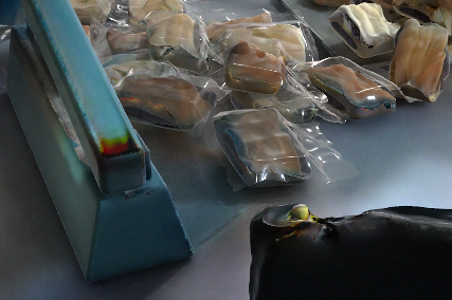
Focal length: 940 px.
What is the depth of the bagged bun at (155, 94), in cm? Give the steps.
Real span ≈ 11.2 cm
Opposite edges: (114, 84), (213, 108)
Apparent span = √((213 - 114)² + (108 - 84)²) = 102 px
Depth = focal length × real span / apparent span = 940 × 11.2 / 102 = 103.2 cm
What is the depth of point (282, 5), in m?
1.34
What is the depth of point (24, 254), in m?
0.87
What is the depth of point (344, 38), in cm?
116.3
